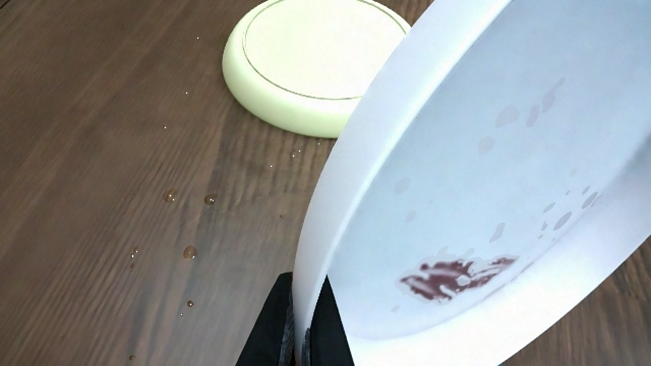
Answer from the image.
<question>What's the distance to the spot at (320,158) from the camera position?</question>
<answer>0.351 m from the camera.</answer>
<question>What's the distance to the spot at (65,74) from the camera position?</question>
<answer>0.386 m from the camera.</answer>
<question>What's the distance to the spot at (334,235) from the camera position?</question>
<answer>0.076 m from the camera.</answer>
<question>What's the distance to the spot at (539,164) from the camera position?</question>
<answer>0.143 m from the camera.</answer>
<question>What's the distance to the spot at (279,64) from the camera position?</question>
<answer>0.378 m from the camera.</answer>
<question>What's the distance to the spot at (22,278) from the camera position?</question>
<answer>0.280 m from the camera.</answer>
